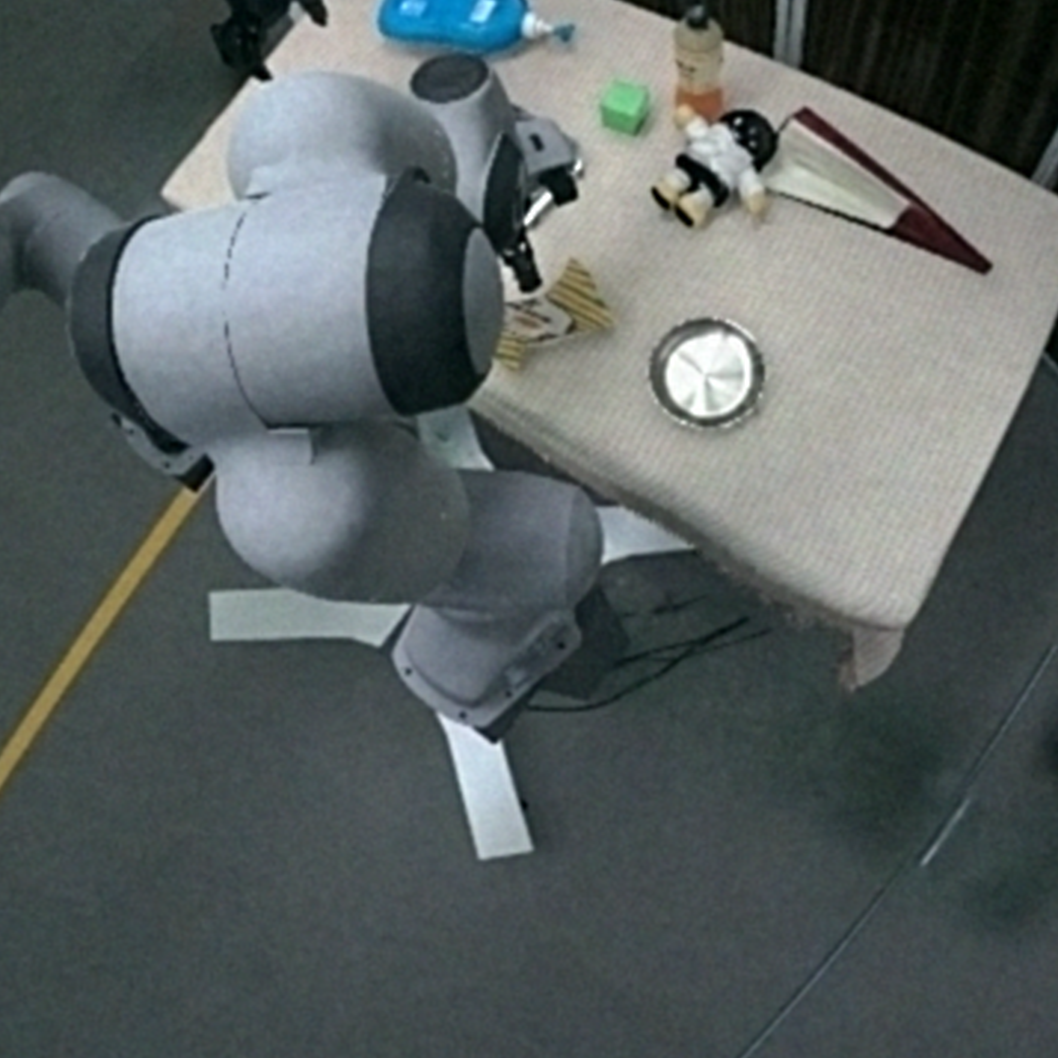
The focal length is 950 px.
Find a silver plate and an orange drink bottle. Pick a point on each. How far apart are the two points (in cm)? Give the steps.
Silver plate: at (721, 389), depth ≈ 108.8 cm
Orange drink bottle: at (689, 57), depth ≈ 107.4 cm
Gap across the image ≈ 40.5 cm
Depth gap = 108.8 − 107.4 = 1.4 cm
Total distance = √(gap across the image² + depth gap²) = √(40.5² + 1.4²) = 40.5 cm
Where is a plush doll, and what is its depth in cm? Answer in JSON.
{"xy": [733, 152], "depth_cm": 111.3}
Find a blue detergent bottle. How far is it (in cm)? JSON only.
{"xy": [451, 16], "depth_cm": 126.6}
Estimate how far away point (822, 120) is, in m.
1.162
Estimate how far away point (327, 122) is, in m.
0.450
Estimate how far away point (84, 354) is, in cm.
42.4
